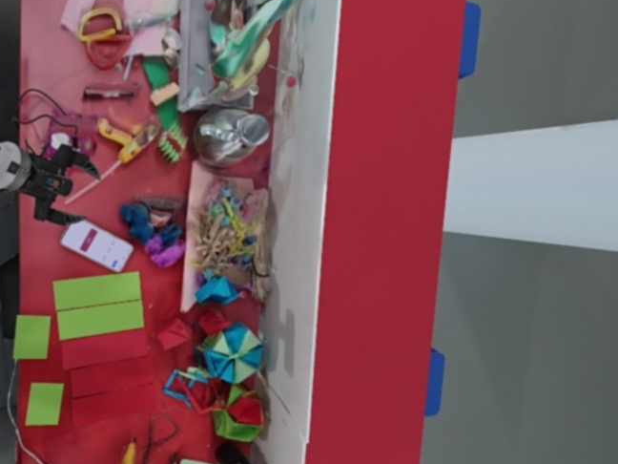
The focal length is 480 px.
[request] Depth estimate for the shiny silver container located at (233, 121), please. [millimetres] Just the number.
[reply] 1109
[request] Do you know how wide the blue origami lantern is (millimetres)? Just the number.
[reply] 169
